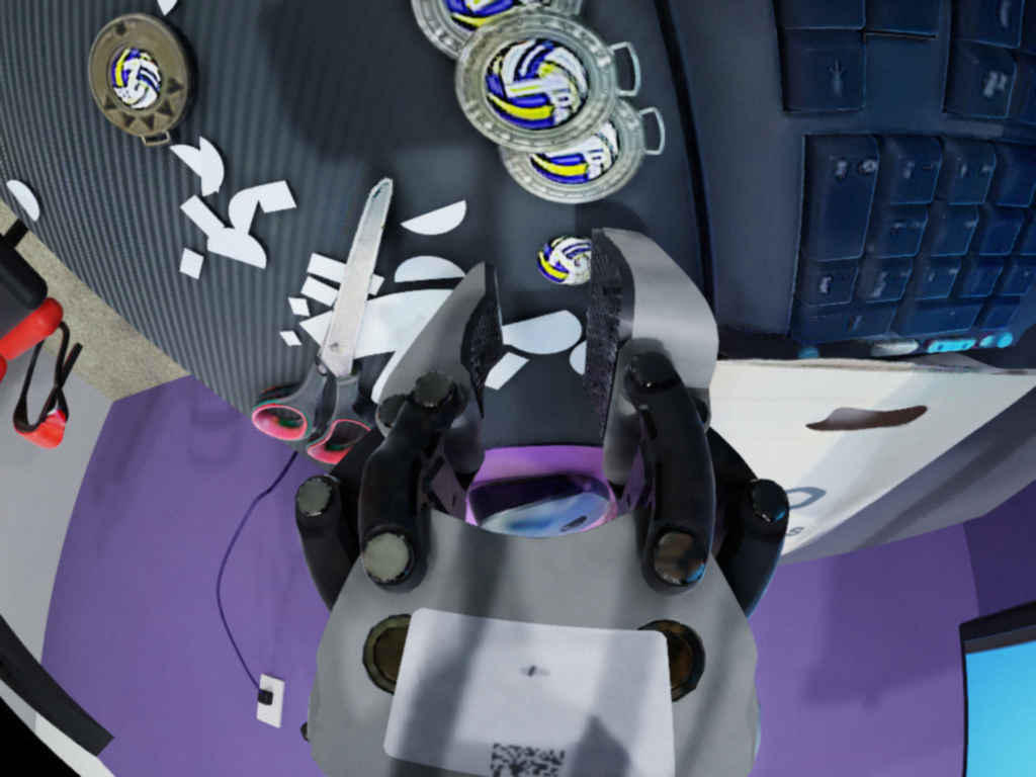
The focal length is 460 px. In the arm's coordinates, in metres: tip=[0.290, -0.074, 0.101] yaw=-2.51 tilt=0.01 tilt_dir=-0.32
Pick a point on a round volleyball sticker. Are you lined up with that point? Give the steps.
Round volleyball sticker: pixel (560, 256)
Going straight down, the gripper lands at: (543, 255)
Error right in the image ≈ 0.005 m
Error up in the image ≈ 0.000 m
Image right, in the arm's axes = (cos(yaw), sin(yaw)) = (cos(-2.51), sin(-2.51)) = (-0.807, -0.590)
Image up, in the arm's axes = (-sin(yaw), cos(yaw)) = (0.590, -0.807)
Move = error right × image right + error up × image up = 0.005 × (-0.807, -0.590) + 0.000 × (0.590, -0.807) = (-0.004, -0.003) m
New position = tip + move = (0.290, -0.074) + (-0.004, -0.003) = (0.286, -0.077) m
Distance to move = √((-0.004)² + (-0.003)²) = 0.005 m
Lined up (within 0.02 m)? 0.005 < 0.02, so yes
